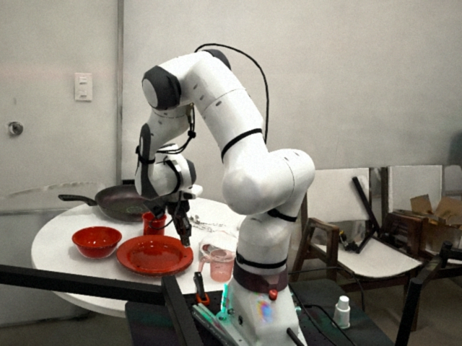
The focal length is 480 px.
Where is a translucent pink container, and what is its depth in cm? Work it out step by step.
Pixel: (220, 274)
Opposite edges: (212, 280), (219, 248)
Apparent size = √((219 − 212)² + (280 − 248)²) = 33 px
Physical size ≈ 10.4 cm
Depth = focal length × physical size / apparent size = 480 × 10.4 / 33 = 151.3 cm
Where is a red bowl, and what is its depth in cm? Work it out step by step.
Pixel: (105, 241)
Opposite edges: (73, 242), (118, 242)
Apparent size = 118 − 73 = 45 px
Physical size ≈ 14.5 cm
Depth = focal length × physical size / apparent size = 480 × 14.5 / 45 = 154.7 cm
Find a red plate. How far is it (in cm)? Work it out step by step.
Pixel: (143, 256)
Opposite edges: (116, 254), (193, 254)
Apparent size = 193 − 116 = 77 px
Physical size ≈ 25.7 cm
Depth = focal length × physical size / apparent size = 480 × 25.7 / 77 = 160.2 cm
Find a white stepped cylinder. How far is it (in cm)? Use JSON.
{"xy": [343, 307], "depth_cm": 115.1}
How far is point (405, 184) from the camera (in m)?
2.846
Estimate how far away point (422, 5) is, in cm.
256.1
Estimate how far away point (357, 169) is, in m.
2.735
